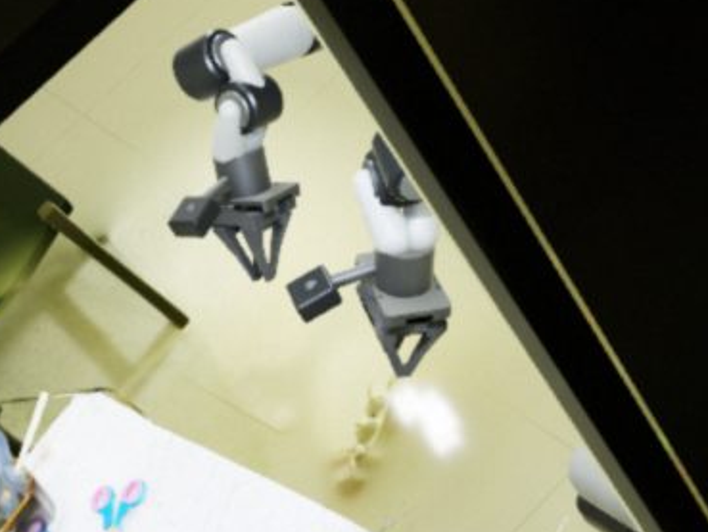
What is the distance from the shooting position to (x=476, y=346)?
2947 millimetres

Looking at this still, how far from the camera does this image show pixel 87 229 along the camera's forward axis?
12.182 ft

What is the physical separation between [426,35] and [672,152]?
0.644ft

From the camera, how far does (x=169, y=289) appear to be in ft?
11.29

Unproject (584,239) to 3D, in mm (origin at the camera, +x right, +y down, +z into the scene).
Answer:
(125, -15, 935)

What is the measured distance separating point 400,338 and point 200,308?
5.596 feet

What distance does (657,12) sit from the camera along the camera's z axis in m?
0.90

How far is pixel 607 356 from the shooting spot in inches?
39.21

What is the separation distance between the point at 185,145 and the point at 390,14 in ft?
9.72

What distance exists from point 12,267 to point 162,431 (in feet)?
3.57

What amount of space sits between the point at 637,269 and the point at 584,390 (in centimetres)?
7.9

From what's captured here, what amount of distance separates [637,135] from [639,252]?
7.2 cm

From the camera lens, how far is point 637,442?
3.413 feet

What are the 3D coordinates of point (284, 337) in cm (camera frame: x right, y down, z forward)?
(-12.9, 13.2, 318.8)

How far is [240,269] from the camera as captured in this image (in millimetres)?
3377

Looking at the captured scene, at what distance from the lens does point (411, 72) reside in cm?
83.6

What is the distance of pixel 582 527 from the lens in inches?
102.67

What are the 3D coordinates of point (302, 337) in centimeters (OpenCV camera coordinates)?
(-9.6, 13.1, 316.6)
